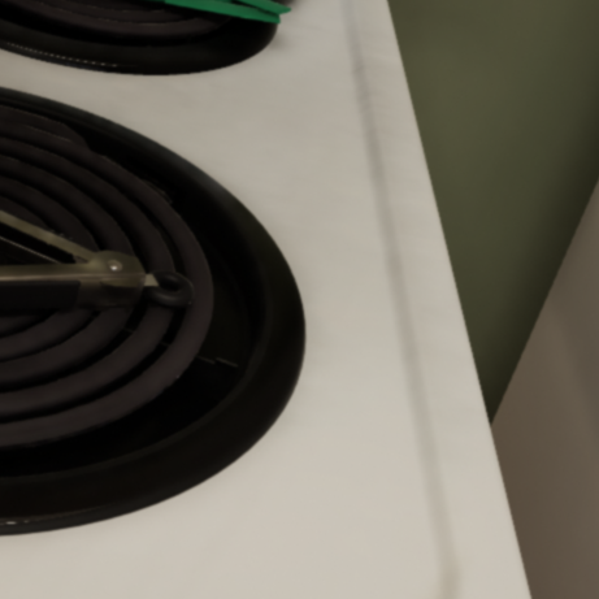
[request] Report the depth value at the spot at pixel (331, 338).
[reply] 47.1 centimetres
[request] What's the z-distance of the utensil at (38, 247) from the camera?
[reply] 44.3 centimetres
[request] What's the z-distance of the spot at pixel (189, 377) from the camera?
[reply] 43.8 centimetres
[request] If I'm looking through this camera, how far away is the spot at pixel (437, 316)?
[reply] 48.8 centimetres
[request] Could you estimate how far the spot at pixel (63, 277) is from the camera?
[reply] 42.0 centimetres
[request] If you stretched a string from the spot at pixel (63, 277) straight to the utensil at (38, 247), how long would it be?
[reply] 2.8 centimetres
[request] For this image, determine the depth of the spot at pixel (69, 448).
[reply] 40.6 centimetres
